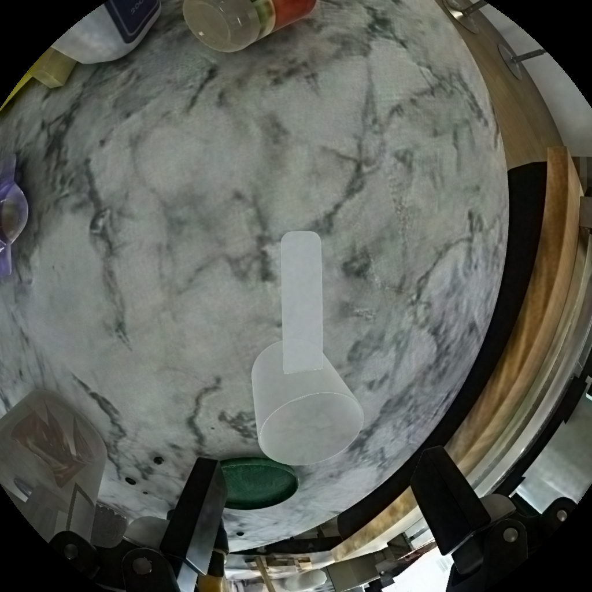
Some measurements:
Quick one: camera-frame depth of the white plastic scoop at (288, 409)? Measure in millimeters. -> About 133 mm.
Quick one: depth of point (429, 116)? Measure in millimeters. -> About 110 mm.
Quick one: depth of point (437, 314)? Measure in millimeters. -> About 151 mm.
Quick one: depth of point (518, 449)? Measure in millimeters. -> About 138 mm.
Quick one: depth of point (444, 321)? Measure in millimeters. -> About 155 mm.
